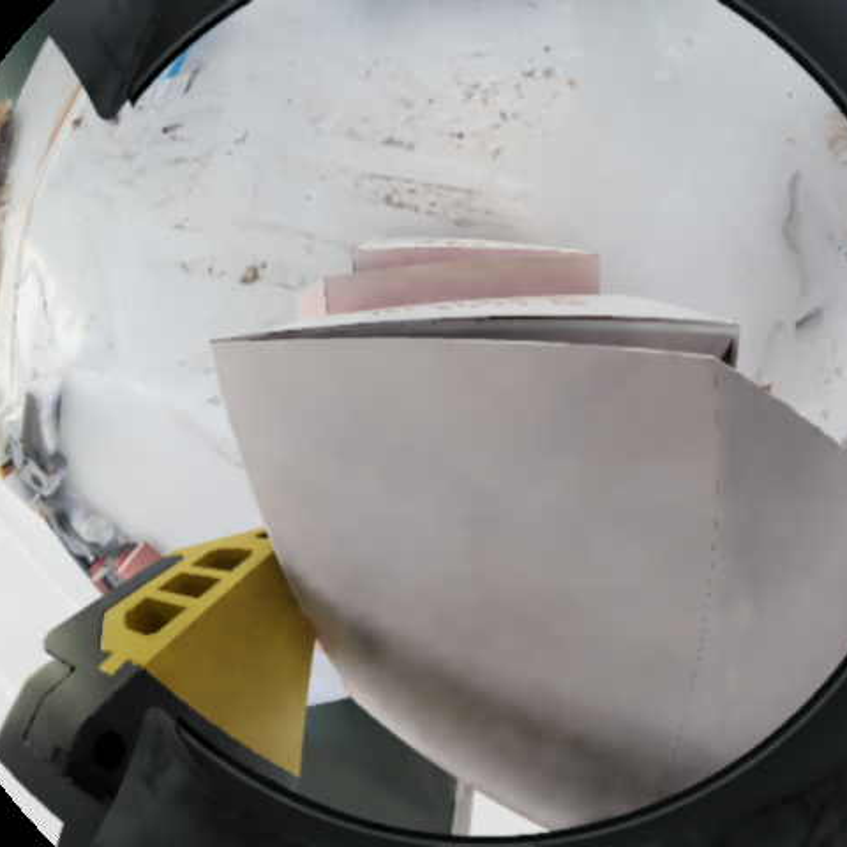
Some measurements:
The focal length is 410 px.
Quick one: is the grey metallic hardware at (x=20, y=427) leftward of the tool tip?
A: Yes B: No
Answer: A
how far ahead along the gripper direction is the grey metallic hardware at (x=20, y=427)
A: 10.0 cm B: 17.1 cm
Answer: A
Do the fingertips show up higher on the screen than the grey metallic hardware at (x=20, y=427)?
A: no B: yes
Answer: A
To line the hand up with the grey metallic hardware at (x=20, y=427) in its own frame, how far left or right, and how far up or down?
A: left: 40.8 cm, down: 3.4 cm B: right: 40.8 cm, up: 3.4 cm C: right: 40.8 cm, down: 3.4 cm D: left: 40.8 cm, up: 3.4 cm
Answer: A
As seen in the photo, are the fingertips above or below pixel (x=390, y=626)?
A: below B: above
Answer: B
